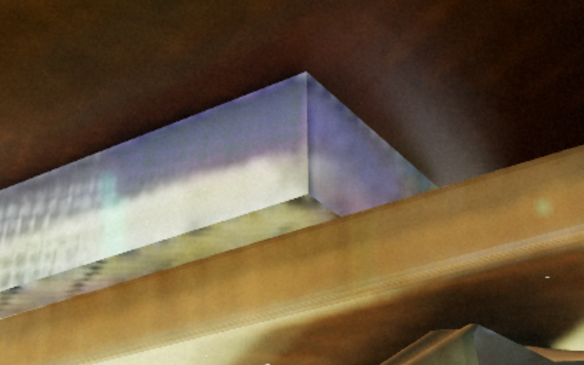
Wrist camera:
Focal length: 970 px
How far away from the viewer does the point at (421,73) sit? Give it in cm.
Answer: 30.6 centimeters
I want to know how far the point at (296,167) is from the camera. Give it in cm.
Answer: 29.1 centimeters
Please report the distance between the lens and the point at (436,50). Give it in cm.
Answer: 29.6 centimeters
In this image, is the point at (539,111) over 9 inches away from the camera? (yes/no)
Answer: yes
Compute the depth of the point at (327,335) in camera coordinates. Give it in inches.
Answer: 7.1 inches
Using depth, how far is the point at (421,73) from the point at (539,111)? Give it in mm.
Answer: 48 millimeters
